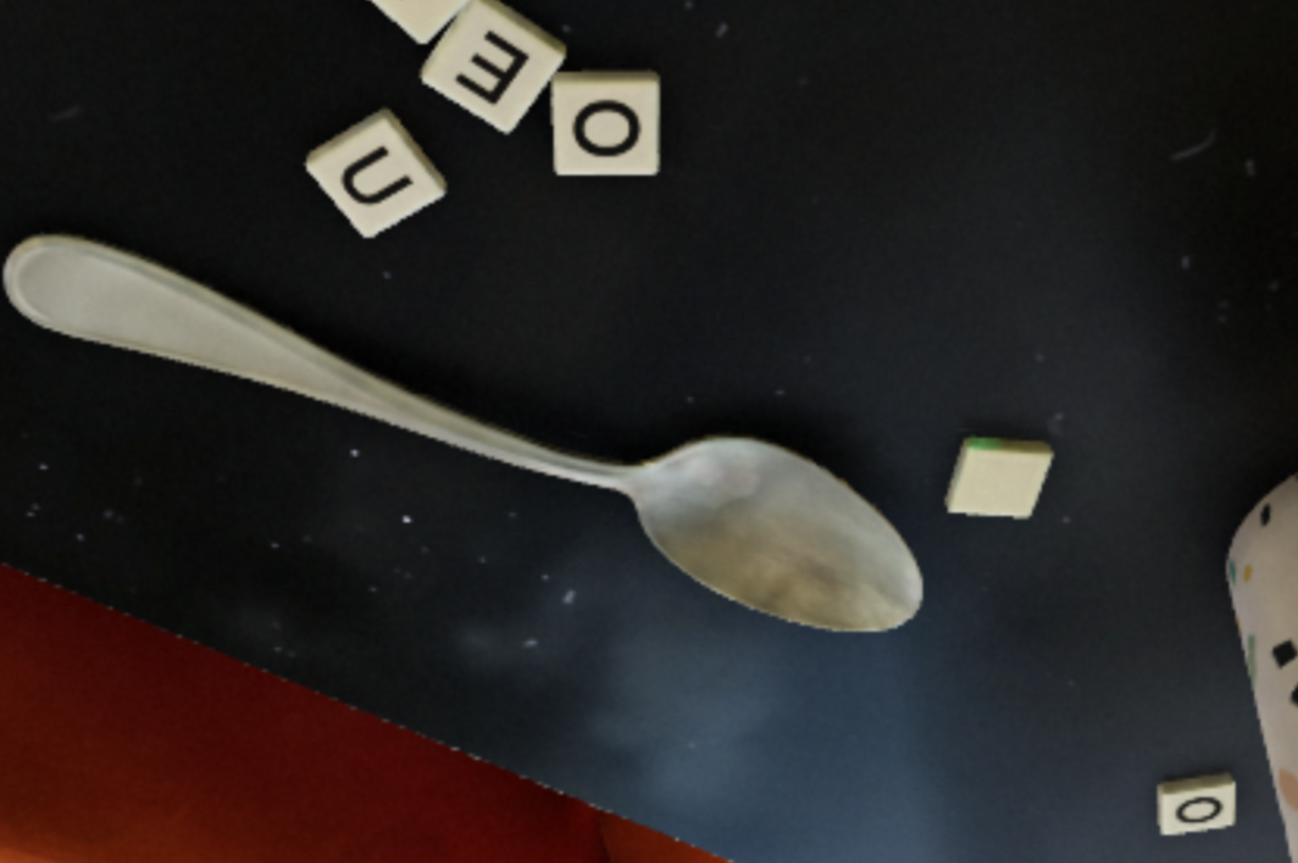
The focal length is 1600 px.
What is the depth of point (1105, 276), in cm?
30.9
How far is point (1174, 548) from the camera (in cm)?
36.0
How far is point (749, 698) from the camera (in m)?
0.394
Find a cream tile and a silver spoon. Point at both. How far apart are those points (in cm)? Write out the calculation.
Cream tile: pixel (999, 489), depth ≈ 34.2 cm
Silver spoon: pixel (842, 570), depth ≈ 34.8 cm
Gap in the image plane ≈ 3.7 cm
Depth gap = 34.8 − 34.2 = 0.6 cm
Straight-line distance = √(gap in the image plane² + depth gap²) = √(3.7² + 0.6²) = 3.7 cm
